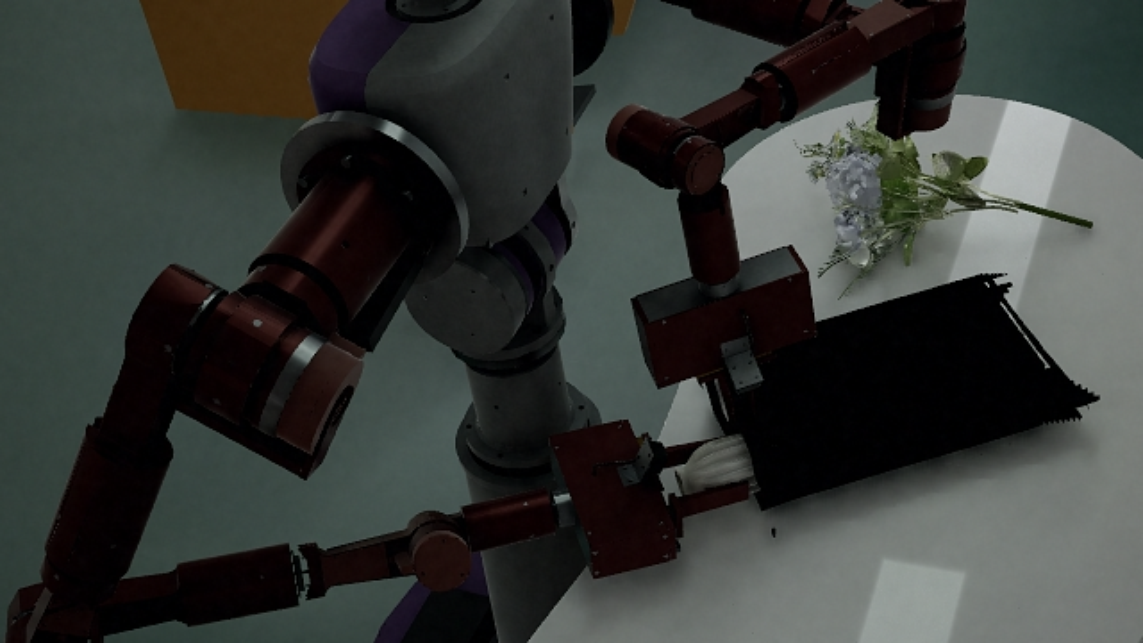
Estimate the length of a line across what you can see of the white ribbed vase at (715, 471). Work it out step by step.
True size ≈ 7.5 cm
Opposite edges: (677, 483), (751, 461)
Size in the image = √((751 - 677)² + (483 - 461)²) = 77 px
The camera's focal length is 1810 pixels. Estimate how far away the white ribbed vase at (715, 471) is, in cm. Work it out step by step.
Depth = focal length × true size / size in the image = 1810 × 7.5 / 77 = 176.3 cm
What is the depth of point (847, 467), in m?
1.75
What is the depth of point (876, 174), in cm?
200.4
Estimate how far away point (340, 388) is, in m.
1.39
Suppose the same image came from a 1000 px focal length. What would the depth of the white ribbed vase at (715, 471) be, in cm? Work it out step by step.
Depth = focal length × true size / size in the image = 1000 × 7.5 / 77 = 97.4 cm
